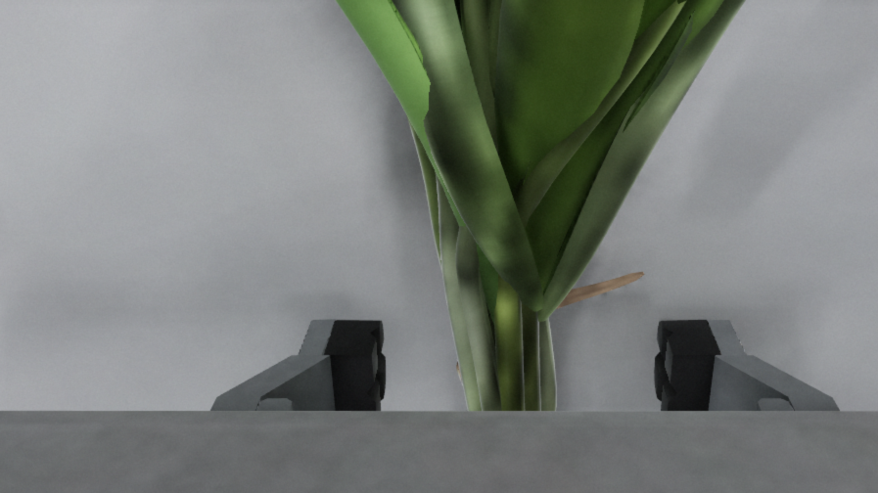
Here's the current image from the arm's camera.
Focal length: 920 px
Need the vertical delta between the gripper's pointing axis and the spot at (805, 62) in tool coordinates.
5.5cm up
Camera-to-spot at (718, 193) range?
About 21.5cm
Please say distance from gripper finger tip until the spot at (652, 257).
About 4.5cm
alignment move for the spot at (718, 193)?
4.7cm right, 2.4cm up
what's the side-to-side gap from the fingers to the spot at (805, 62)
6.3cm right
Along the line the hand is pointing, how far ahead of the fingertips does the spot at (805, 62) lie?
About 2.9cm
